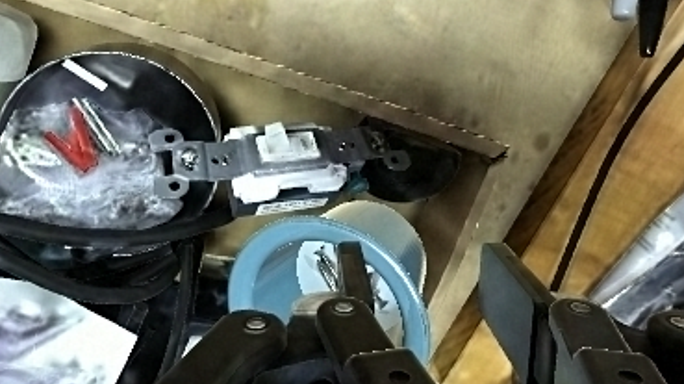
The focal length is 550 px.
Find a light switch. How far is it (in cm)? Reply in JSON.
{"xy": [266, 175], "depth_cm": 21.1}
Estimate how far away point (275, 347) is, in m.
0.105
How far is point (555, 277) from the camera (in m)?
0.277
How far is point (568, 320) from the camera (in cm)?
11.3
